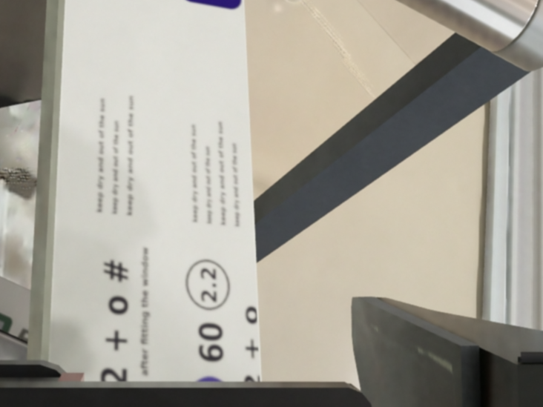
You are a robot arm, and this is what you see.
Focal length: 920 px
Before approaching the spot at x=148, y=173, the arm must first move 0.1 inches left and 1.6 inches up.
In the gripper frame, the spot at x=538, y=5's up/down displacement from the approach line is 4.2 inches up.
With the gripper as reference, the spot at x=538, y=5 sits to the right.
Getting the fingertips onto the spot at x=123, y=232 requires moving 0.3 inches left, 1.0 inches up and 1.4 inches forward.
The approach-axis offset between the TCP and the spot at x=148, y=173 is 1.8 inches.
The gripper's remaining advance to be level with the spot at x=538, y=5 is 5.9 inches.
